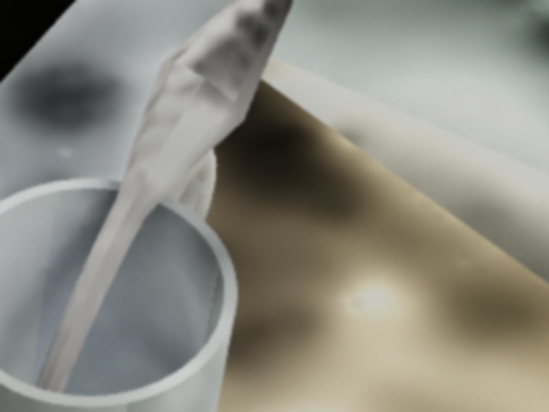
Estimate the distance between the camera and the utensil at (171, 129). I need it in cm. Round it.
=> Roughly 73 cm.
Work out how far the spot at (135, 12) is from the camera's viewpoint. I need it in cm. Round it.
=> It's about 92 cm away.
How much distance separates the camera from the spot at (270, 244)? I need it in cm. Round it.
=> Somewhere near 84 cm.
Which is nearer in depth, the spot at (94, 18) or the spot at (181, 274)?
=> The spot at (181, 274) is nearer the lens.
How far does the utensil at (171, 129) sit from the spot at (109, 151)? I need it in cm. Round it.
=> I get 15 cm.
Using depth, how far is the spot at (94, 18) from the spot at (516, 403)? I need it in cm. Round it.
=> Best guess: 19 cm.
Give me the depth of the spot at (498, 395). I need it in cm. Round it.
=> It's about 81 cm away.
